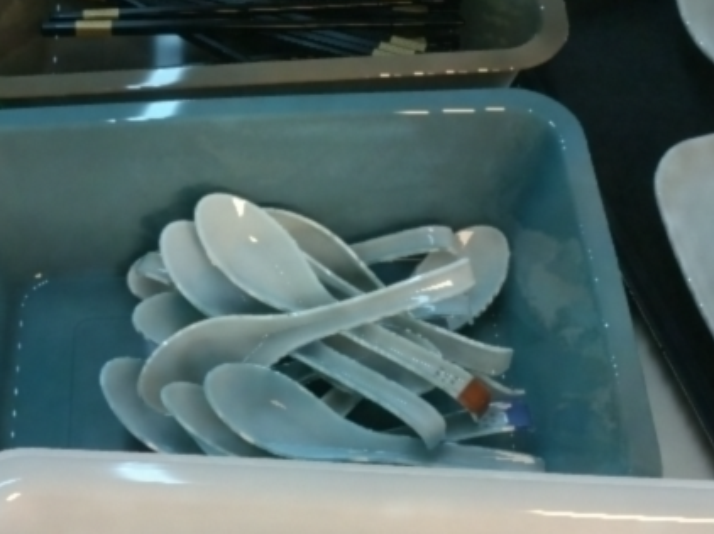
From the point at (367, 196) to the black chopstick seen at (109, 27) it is 0.195 m.
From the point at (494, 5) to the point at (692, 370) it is 0.223 m.
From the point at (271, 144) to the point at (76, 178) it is 0.094 m.
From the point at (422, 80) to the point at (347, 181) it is 0.063 m.
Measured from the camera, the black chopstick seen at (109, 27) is 0.712 m away.
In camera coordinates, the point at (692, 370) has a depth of 0.612 m.
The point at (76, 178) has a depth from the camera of 0.602 m.
